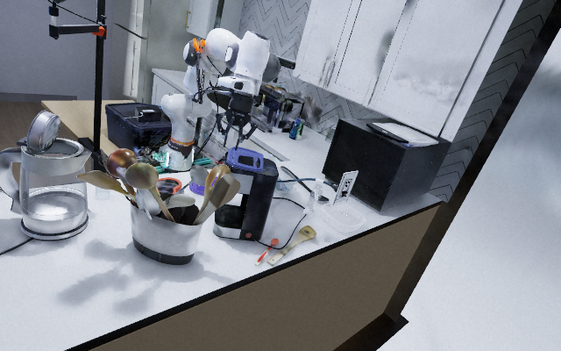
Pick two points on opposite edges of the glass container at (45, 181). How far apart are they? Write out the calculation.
Actual size ≈ 27.0 cm
Opposite edges: (14, 212), (83, 146)
Size in the image = √((83 − 14)² + (212 − 146)²) = 95 px
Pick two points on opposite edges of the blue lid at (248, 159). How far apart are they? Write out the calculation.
Actual size ≈ 11.9 cm
Opposite edges: (227, 155), (263, 162)
Size in the image = √((263 − 227)² + (162 − 155)²) = 37 px
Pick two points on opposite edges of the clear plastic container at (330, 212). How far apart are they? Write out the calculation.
Actual size ≈ 17.6 cm
Opposite edges: (323, 204), (359, 228)
Size in the image = √((359 − 323)² + (228 − 204)²) = 43 px
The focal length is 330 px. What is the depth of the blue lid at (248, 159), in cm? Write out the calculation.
Distance = focal length × actual size / size in the image = 330 × 11.9 / 37 = 106.1 cm
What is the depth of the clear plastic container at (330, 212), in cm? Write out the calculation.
Distance = focal length × actual size / size in the image = 330 × 17.6 / 43 = 135.1 cm
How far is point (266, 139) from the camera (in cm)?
206.5
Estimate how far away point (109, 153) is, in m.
1.773
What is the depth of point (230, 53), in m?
1.014
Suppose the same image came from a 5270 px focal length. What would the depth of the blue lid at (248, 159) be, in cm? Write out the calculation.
Distance = focal length × actual size / size in the image = 5270 × 11.9 / 37 = 1694.9 cm
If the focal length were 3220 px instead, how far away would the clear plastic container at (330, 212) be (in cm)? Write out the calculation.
Distance = focal length × actual size / size in the image = 3220 × 17.6 / 43 = 1318.0 cm
